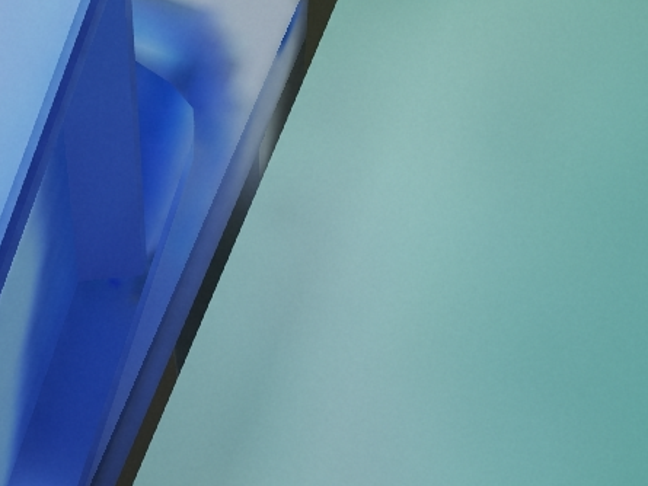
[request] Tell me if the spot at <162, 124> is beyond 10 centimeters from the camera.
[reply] yep
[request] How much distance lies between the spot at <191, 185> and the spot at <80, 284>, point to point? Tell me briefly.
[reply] About 3.2 centimeters apart.
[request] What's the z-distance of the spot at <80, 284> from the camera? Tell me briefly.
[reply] About 33.5 centimeters from the camera.
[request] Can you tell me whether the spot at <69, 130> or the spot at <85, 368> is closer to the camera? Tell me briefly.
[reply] It looks like the spot at <69, 130> is nearer.
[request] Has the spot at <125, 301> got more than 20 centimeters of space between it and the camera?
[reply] yep
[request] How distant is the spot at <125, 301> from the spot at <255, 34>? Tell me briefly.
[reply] About 6.4 centimeters.
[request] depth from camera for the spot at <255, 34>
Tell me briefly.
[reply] It's roughly 36.6 centimeters from the lens.
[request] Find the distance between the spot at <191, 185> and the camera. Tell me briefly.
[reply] Somewhere near 35.4 centimeters.
